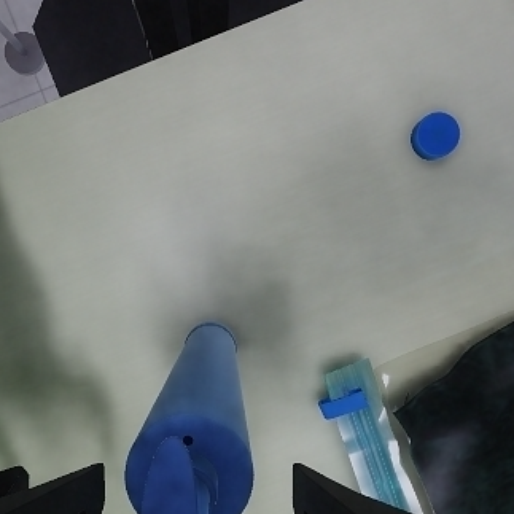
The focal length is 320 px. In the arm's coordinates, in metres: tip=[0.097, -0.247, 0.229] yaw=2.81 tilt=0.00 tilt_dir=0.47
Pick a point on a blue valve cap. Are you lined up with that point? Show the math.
Blue valve cap: pixel (441, 129)
Where the gripper would land: (213, 354)
Offset right in the picture ≈ 0.186 m
Offset up in the picture ≈ 0.186 m
Picture right, in the arm's axes = (cos(yaw), sin(yaw)) = (cos(2.81), sin(2.81)) = (-0.946, 0.326)
Picture up, in the arm's axes = (-sin(yaw), cos(yaw)) = (-0.326, -0.946)
Move = offset right * picture right + offset up * picture up = 0.186 * (-0.946, 0.326) + 0.186 * (-0.326, -0.946) = (-0.237, -0.115) m
Goal = tip + move = (0.097, -0.247) + (-0.237, -0.115) = (-0.140, -0.362) m
Length of the move = sqrt((-0.237)^2 + (-0.115)^2) = 0.263 m
Lined up (within 0.02 m)? 0.263 >= 0.02, so no
